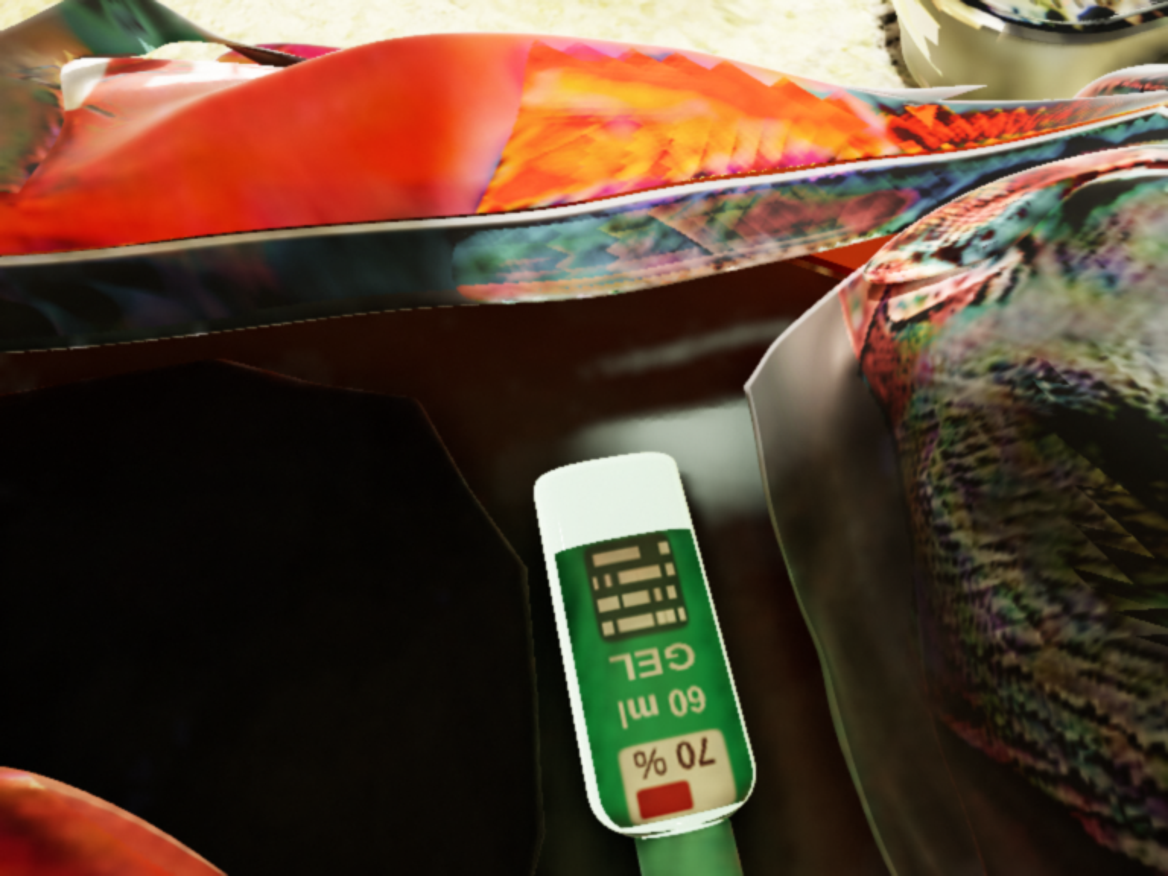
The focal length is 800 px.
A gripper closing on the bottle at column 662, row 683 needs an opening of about 3.9 centimetres.
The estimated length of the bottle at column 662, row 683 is 8.8 centimetres.
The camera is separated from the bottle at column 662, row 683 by 18.4 centimetres.
